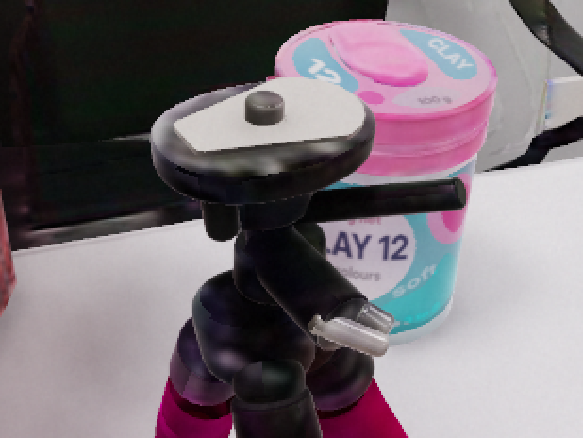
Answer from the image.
Depth-wise, of the spot at pixel column 531, row 80 and the flexible tripod at pixel column 268, row 336, the nearer is the flexible tripod at pixel column 268, row 336.
Along the camera's viewing axis, the spot at pixel column 476, row 146 is 32 centimetres out.
The spot at pixel column 51, row 112 is at a depth of 95 centimetres.
The z-distance from the camera to the spot at pixel column 263, row 252 is 16 centimetres.
The Euclidean distance from the flexible tripod at pixel column 268, row 336 to the spot at pixel column 70, row 110 measures 83 centimetres.
The camera is separated from the spot at pixel column 70, row 110 by 95 centimetres.
The spot at pixel column 331, row 12 appears at a camera distance of 98 centimetres.
The distance between the lens and the spot at pixel column 283, row 29 is 97 centimetres.
